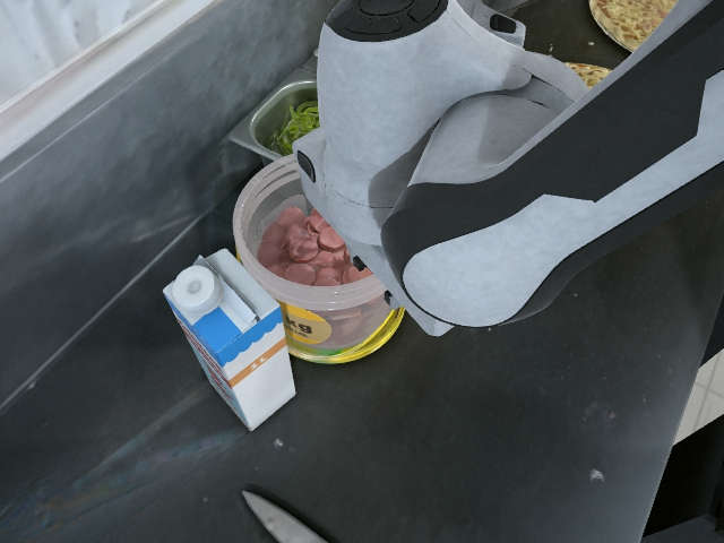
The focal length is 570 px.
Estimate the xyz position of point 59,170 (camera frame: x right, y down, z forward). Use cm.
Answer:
(-29.1, -9.7, 54.8)

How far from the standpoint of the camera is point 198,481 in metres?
0.60

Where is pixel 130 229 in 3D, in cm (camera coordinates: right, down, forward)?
(-27.3, -5.0, 67.3)

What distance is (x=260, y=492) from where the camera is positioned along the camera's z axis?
592 mm

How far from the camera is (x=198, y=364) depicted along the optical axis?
670 mm

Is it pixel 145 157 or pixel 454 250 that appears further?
pixel 145 157

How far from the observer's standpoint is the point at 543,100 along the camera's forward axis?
32.0 centimetres

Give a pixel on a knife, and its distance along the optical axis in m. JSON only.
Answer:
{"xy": [289, 531], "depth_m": 0.562}

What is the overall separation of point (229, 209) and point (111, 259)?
0.18 metres

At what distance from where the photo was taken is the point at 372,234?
1.419 feet

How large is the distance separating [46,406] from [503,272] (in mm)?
579

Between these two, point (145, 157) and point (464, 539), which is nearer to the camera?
point (464, 539)

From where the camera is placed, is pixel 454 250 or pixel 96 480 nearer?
pixel 454 250

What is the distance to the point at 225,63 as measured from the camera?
0.68 m

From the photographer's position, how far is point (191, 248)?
0.76 meters

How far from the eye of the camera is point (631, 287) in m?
0.73

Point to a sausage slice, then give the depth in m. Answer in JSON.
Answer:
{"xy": [296, 248], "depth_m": 0.671}

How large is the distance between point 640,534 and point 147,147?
65.9cm

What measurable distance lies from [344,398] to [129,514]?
24.9 centimetres
